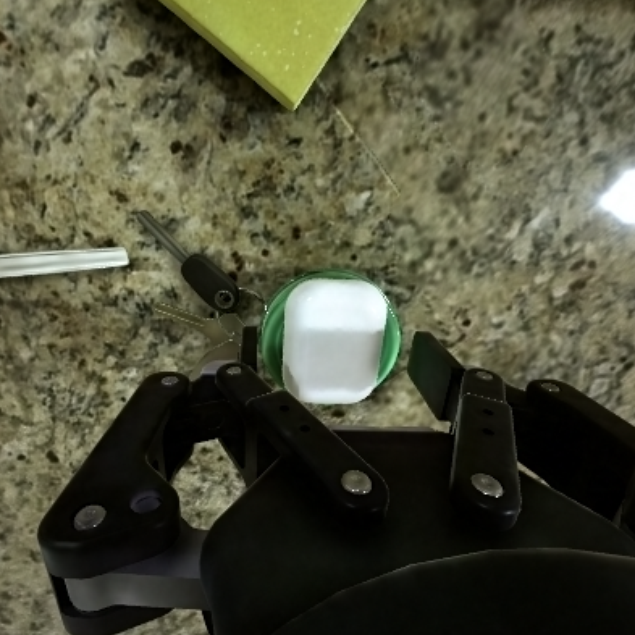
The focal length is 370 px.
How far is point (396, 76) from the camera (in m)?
0.157
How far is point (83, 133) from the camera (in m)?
0.163
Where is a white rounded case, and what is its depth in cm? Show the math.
Pixel: (349, 317)
Edges: (330, 403), (336, 279)
Apparent span = sqrt((336 - 330)**2 + (403 - 279)**2) = 124 px
Physical span ~ 5.7 cm
Depth = focal length * physical span / apparent span = 370 * 5.7 / 124 = 17.0 cm
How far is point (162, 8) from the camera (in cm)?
14.7
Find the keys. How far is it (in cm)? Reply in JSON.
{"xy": [223, 333], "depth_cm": 19.4}
